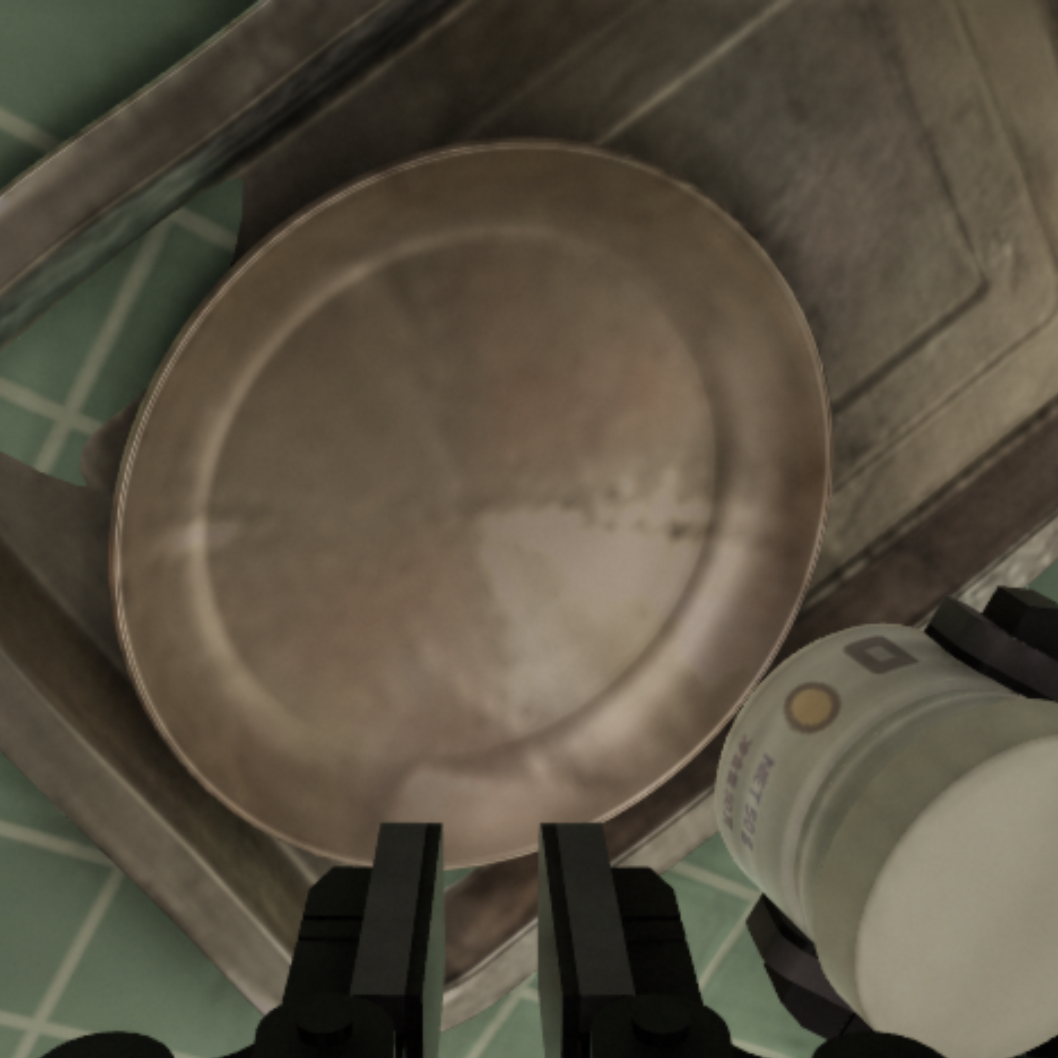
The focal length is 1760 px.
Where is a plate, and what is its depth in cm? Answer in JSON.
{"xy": [356, 435], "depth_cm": 31.0}
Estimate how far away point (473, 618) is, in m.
0.34
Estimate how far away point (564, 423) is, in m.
0.33
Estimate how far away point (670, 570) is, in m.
0.35
